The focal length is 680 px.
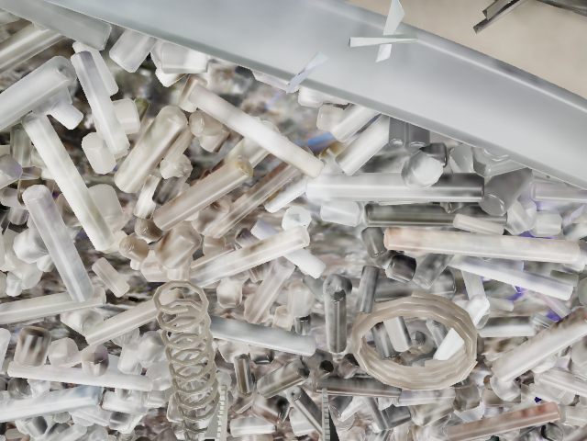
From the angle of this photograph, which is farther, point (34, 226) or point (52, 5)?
point (34, 226)

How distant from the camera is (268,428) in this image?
6.39 inches

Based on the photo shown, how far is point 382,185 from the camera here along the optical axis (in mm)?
120

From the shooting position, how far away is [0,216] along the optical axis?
0.130m

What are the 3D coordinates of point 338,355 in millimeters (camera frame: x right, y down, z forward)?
(11, 34, 173)

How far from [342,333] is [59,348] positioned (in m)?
0.060

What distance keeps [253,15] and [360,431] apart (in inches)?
4.73

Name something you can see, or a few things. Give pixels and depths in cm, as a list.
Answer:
- spring (179, 377): 13.5 cm
- long slender cylinder (419, 242): 12.2 cm
- small ring (424, 305): 13.2 cm

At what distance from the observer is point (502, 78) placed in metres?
0.097

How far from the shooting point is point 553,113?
102mm

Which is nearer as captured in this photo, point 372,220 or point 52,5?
point 52,5

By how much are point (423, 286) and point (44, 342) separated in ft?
0.256

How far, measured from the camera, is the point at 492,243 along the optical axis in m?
0.123

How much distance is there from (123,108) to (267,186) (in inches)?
1.19

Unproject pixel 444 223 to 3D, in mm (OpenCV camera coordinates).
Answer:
(28, 1, 128)

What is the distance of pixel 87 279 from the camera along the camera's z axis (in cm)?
13.1

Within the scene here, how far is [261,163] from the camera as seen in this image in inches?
5.19

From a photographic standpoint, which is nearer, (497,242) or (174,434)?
(497,242)
